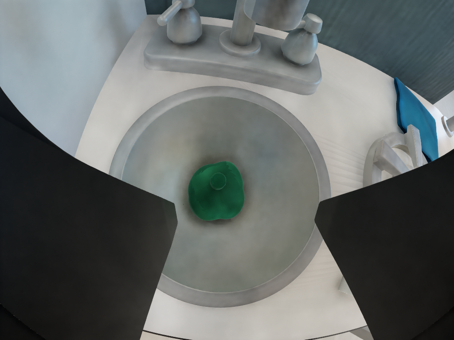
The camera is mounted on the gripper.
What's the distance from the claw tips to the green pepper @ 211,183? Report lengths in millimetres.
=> 66 millimetres
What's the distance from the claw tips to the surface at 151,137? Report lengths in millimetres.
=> 100 millimetres
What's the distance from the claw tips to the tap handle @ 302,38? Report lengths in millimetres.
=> 136 millimetres
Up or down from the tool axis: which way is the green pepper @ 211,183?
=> down
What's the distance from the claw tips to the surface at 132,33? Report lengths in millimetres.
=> 208 millimetres
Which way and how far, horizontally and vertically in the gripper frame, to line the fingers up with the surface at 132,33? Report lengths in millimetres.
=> left 108 millimetres; up 112 millimetres
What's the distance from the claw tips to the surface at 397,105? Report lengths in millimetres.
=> 244 millimetres
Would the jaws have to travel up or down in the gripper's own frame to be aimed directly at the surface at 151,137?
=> up
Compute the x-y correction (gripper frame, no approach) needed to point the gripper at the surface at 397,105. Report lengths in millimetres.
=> right 203 millimetres; up 48 millimetres
